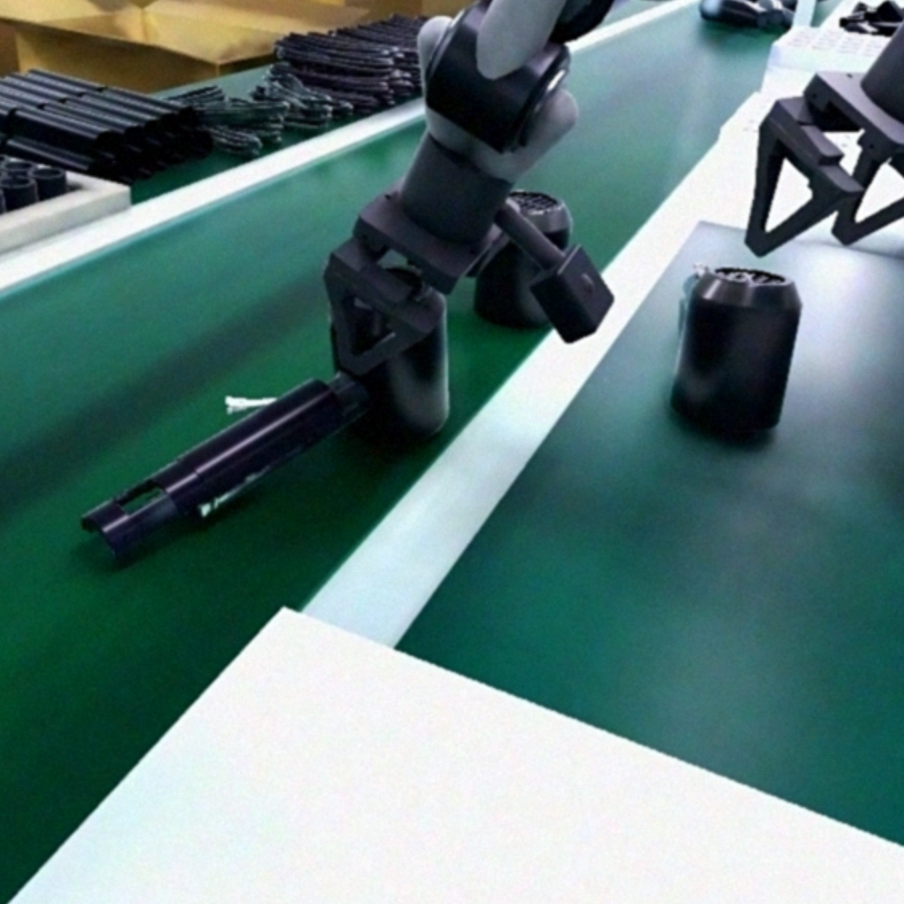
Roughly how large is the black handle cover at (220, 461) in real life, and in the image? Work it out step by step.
Actual size: about 15.9 cm
Edge pixels: (101, 536), (334, 391)
Size in pixels = sqrt((334 - 101)^2 + (536 - 391)^2) = 274 px
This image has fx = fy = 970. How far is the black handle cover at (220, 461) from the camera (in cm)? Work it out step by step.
Depth = focal length * actual size / size in pixels = 970 * 15.9 / 274 = 56.3 cm
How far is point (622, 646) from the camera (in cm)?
47.5
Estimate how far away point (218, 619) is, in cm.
47.6
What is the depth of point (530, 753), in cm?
23.3
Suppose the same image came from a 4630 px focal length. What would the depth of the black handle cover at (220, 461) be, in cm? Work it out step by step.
Depth = focal length * actual size / size in pixels = 4630 * 15.9 / 274 = 268.7 cm
